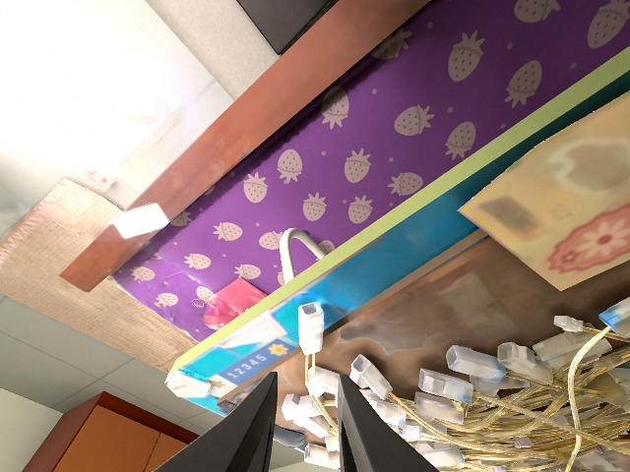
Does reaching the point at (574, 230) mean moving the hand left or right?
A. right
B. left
A.

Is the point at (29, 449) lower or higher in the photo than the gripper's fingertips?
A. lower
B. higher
A.

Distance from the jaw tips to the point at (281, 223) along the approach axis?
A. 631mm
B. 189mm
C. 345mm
C.

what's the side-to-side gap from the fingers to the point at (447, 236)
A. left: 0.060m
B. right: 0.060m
B.

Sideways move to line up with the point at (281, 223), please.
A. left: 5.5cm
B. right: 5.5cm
A.

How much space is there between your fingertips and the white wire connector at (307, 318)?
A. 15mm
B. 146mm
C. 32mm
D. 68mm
C.

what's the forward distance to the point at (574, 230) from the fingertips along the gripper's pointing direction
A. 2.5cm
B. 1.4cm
B.

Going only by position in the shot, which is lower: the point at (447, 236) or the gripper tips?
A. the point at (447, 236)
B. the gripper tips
B.

